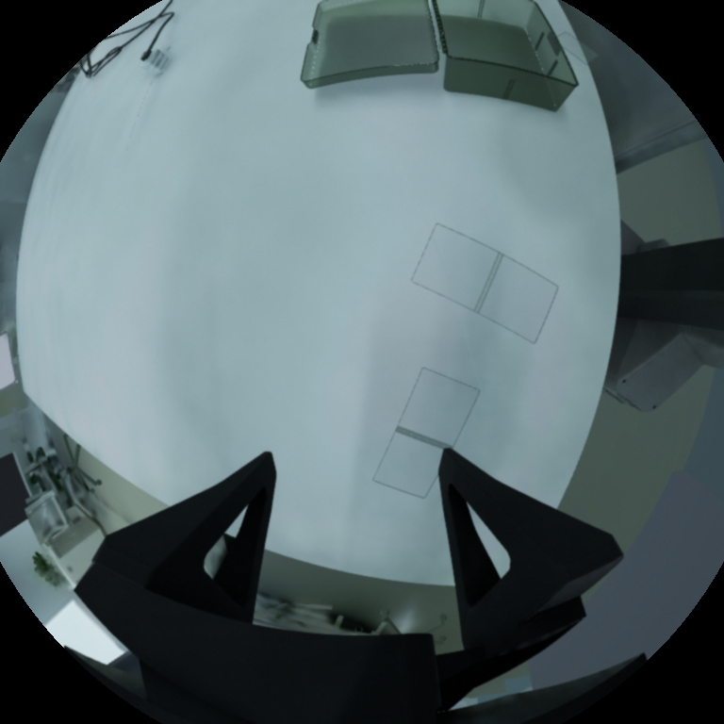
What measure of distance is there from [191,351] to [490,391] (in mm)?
277

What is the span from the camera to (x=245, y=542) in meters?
0.083

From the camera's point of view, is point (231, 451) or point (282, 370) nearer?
point (282, 370)

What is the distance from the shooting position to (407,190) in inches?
7.57

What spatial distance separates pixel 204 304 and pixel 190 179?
14.1 centimetres

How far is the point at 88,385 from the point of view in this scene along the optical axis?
30.2 centimetres

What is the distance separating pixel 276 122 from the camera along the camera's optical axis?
7.62 inches

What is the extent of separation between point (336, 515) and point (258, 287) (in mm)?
228

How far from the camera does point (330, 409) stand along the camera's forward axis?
23.5 centimetres

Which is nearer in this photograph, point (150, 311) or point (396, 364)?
point (396, 364)

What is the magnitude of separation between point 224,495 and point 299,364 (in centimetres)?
16.9

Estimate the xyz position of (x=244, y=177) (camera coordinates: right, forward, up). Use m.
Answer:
(-0.108, 0.209, 0.170)

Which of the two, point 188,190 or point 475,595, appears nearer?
point 475,595

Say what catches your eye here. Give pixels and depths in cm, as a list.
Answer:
- long clear divider [447,416]: 21.7 cm

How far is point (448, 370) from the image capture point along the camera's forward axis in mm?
214

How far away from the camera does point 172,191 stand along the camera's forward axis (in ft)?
0.729

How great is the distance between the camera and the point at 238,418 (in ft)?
0.831

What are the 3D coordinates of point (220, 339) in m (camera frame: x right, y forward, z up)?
(-0.131, 0.241, 0.021)
